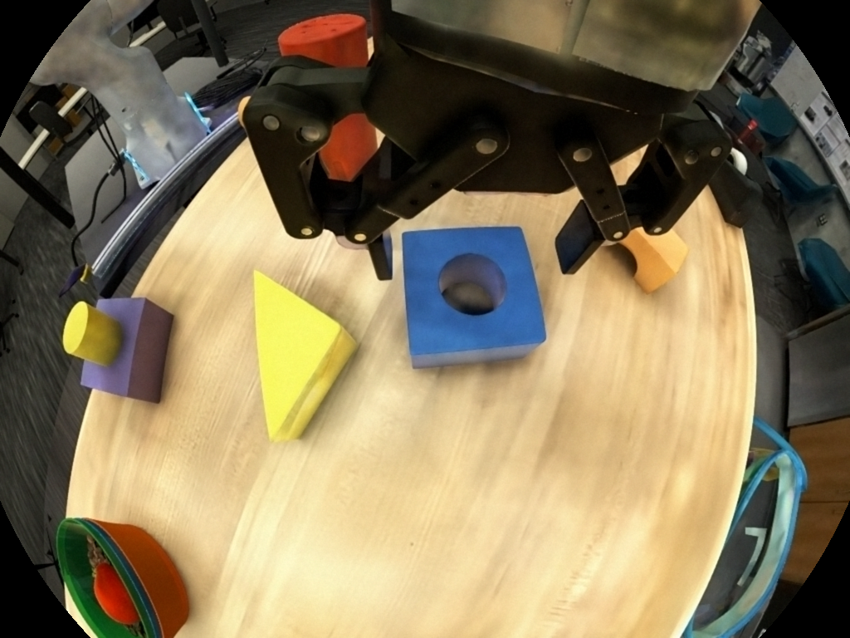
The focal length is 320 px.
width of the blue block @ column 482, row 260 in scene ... 75mm
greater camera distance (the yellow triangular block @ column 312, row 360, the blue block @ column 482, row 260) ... the blue block
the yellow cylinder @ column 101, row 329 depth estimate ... 139mm
